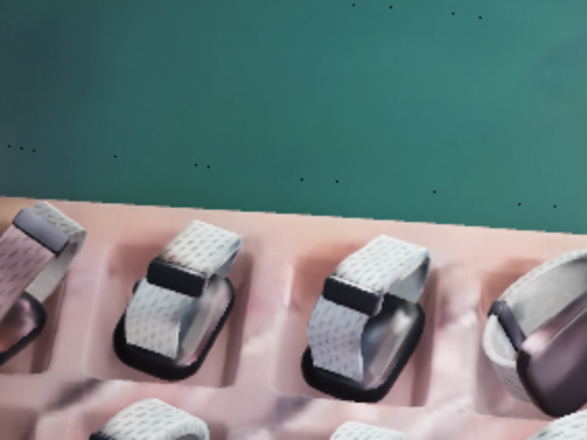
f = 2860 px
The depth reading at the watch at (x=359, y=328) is 105.6 centimeters.
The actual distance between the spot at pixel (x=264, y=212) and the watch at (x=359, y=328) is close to 12.7 centimeters.
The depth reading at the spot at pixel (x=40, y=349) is 110.1 centimeters.
